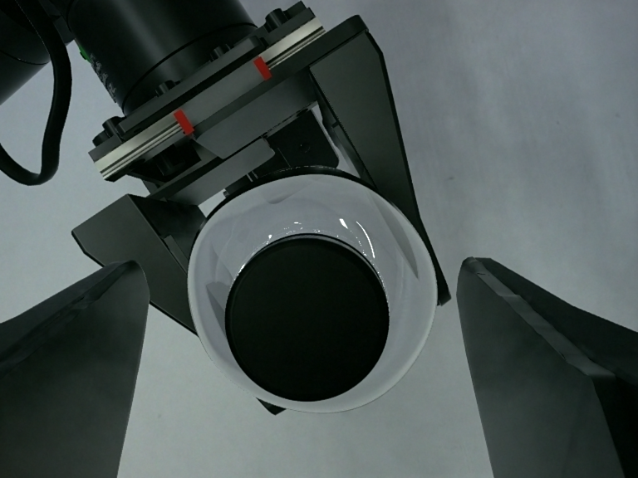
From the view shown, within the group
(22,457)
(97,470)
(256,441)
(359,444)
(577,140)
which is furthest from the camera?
(256,441)

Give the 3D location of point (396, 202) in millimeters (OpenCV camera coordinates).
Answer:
(22, -10, 212)

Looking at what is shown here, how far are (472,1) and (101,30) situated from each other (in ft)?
0.931

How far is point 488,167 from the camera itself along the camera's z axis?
0.439 meters

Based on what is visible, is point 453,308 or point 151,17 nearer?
point 151,17

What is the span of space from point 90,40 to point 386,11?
0.278m

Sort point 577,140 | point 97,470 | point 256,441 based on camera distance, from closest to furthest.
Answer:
point 97,470 < point 577,140 < point 256,441

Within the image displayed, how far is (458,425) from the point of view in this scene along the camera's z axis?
42.2cm

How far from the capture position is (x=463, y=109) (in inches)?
17.78

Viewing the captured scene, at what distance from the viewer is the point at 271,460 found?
0.471m

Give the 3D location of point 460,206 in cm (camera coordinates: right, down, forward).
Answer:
(8.4, -2.0, 44.2)

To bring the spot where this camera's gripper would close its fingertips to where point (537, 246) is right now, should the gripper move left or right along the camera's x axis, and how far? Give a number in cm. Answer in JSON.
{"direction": "right", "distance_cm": 12.7}

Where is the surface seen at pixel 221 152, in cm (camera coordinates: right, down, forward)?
(-3.3, -3.0, 25.3)

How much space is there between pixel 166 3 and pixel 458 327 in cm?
26.4

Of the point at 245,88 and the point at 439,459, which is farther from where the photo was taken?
the point at 439,459

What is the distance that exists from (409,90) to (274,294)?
360 millimetres

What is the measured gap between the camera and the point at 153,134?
0.223 m

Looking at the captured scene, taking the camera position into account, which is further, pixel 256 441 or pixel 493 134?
pixel 256 441

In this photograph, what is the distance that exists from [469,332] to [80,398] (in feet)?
0.236

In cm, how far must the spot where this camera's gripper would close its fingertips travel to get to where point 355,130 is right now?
7.7

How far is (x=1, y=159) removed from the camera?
0.276 m

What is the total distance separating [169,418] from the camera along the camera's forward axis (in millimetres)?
512

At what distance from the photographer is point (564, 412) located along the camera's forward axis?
0.093 m

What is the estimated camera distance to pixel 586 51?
16.68 inches

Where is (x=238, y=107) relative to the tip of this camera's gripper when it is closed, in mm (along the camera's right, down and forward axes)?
(-20, -41, 70)

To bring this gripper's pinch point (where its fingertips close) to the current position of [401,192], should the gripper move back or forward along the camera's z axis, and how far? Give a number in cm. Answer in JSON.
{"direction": "forward", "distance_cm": 6.7}

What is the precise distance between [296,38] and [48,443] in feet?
0.496
